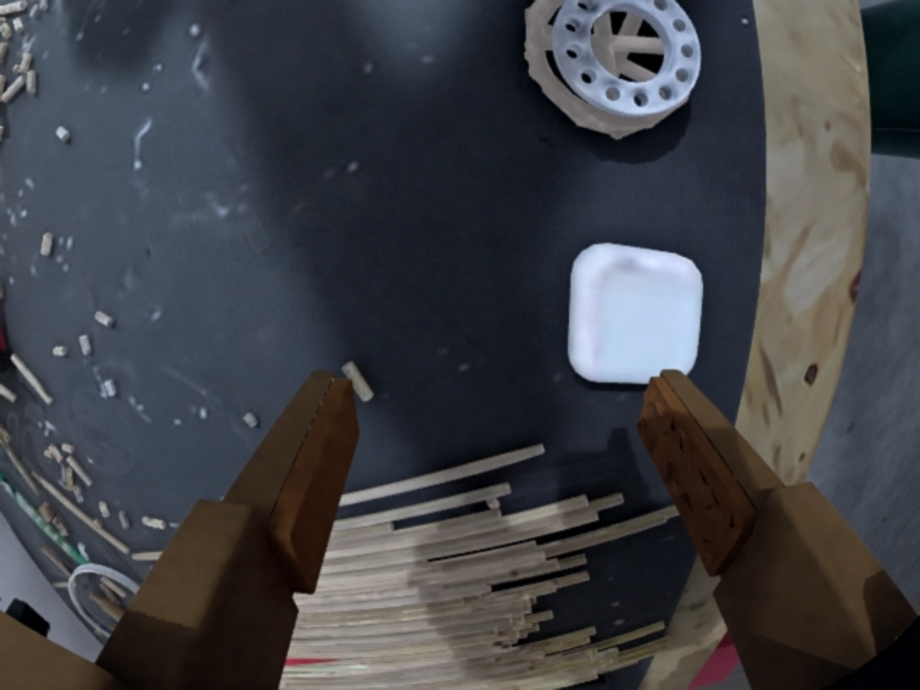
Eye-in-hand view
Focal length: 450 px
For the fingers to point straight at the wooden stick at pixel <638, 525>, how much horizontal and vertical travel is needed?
right: 0.072 meters / down: 0.105 meters
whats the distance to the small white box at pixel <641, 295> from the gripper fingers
0.076 meters
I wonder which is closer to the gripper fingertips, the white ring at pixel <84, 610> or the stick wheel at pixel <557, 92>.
the stick wheel
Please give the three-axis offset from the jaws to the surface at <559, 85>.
right: 0.021 meters / up: 0.061 meters / forward: 0.067 meters
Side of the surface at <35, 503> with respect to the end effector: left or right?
left
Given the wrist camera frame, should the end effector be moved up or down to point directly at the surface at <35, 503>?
down
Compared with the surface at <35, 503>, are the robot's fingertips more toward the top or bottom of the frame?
top
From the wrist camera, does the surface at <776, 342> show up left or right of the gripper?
right
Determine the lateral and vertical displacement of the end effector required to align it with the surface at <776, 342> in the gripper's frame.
right: 0.123 meters / down: 0.022 meters
